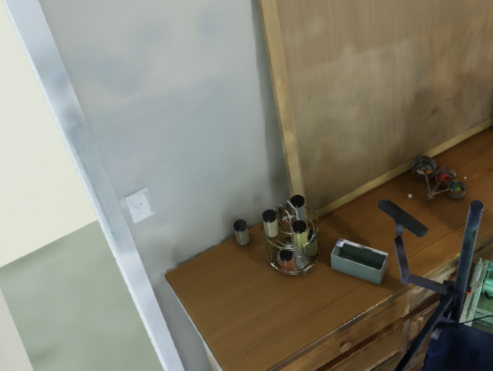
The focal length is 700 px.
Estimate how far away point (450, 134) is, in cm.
256.6
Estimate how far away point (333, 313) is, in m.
2.171
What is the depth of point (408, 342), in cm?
263.5
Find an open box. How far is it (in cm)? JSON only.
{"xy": [371, 269], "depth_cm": 218.6}
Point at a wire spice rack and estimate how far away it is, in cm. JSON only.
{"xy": [300, 258], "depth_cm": 231.3}
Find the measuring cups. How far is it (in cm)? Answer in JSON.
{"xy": [422, 161], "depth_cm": 254.9}
